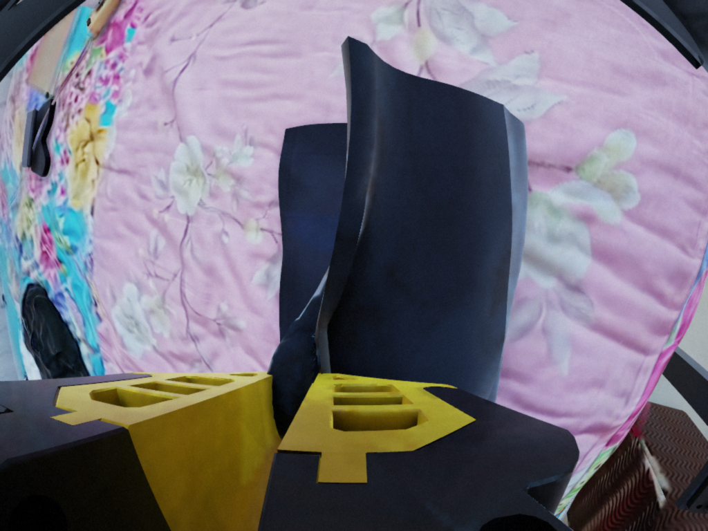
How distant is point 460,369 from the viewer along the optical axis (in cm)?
12.5

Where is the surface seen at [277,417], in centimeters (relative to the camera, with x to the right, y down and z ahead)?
(-1.8, 3.5, 7.2)

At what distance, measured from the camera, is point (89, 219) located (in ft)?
1.545

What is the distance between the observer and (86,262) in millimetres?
490

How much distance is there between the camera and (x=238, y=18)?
1.001 feet

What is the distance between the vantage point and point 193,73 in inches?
12.97

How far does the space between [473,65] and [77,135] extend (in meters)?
0.665

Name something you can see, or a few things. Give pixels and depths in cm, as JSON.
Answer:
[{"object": "crumpled black garment", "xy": [50, 348], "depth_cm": 57.2}, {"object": "dark trousers", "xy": [373, 251], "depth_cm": 9.0}]

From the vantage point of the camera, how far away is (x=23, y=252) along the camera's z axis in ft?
2.192

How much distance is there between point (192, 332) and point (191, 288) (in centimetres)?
5.9

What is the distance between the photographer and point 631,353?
8.64 inches

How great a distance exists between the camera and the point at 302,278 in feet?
1.020

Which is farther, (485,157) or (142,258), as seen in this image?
(142,258)

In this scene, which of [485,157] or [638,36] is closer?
[485,157]

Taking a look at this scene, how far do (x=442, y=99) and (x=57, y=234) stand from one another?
0.786 meters

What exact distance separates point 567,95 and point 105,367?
0.801 metres

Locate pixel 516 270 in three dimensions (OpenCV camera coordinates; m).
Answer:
(0.090, 0.003, 0.176)

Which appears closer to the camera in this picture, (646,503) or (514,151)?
(514,151)
